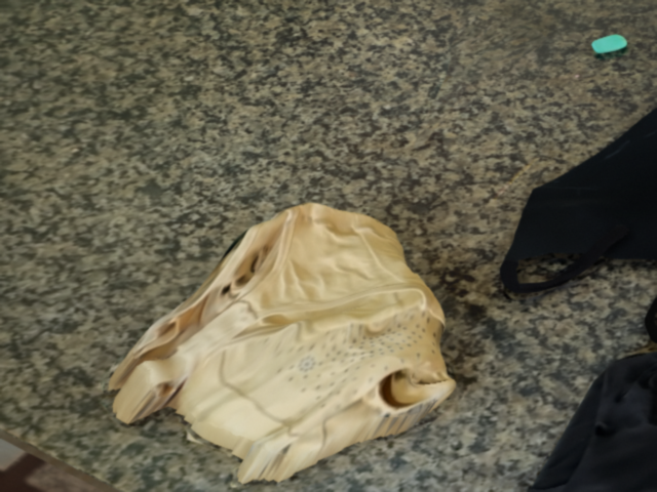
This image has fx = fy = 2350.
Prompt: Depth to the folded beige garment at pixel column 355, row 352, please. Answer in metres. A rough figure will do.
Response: The scene depth at the folded beige garment at pixel column 355, row 352 is 1.8 meters.

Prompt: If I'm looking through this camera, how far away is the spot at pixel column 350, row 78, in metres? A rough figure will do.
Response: From where the picture was taken, the spot at pixel column 350, row 78 is about 2.2 meters away.

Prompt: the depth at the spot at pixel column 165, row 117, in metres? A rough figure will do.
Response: Relative to the camera, the spot at pixel column 165, row 117 sits at a depth of 2.3 meters.

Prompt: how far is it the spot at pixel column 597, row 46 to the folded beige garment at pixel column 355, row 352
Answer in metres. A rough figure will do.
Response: Between the spot at pixel column 597, row 46 and the folded beige garment at pixel column 355, row 352, the distance is 0.5 meters.

